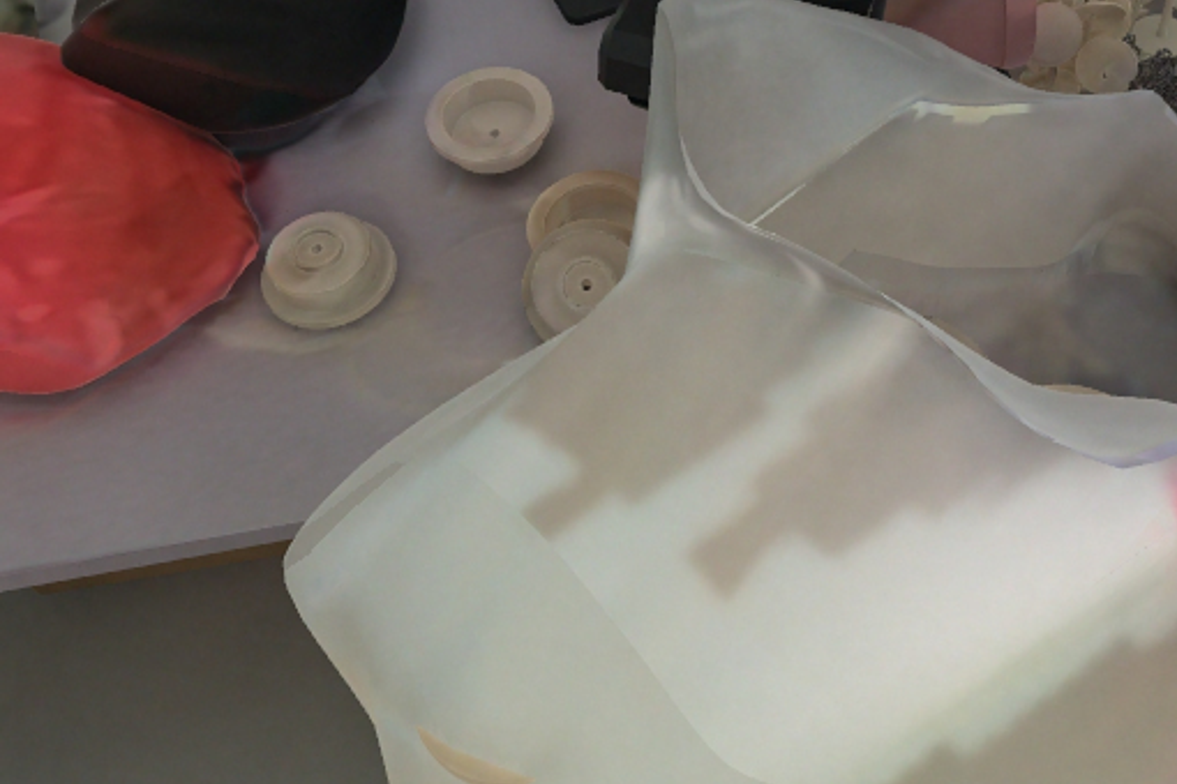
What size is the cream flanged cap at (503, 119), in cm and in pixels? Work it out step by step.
Real span ≈ 7.2 cm
Edge pixels: (424, 119), (551, 119)
Span in pixels = 551 - 424 = 127 px
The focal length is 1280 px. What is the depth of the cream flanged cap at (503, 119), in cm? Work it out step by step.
Distance from the camera = focal length × real span / span in pixels = 1280 × 7.2 / 127 = 72.6 cm
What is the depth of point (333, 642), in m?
0.46
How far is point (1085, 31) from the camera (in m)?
0.72
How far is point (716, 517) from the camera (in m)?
0.37
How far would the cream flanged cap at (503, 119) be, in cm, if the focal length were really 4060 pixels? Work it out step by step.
Distance from the camera = focal length × real span / span in pixels = 4060 × 7.2 / 127 = 230.2 cm
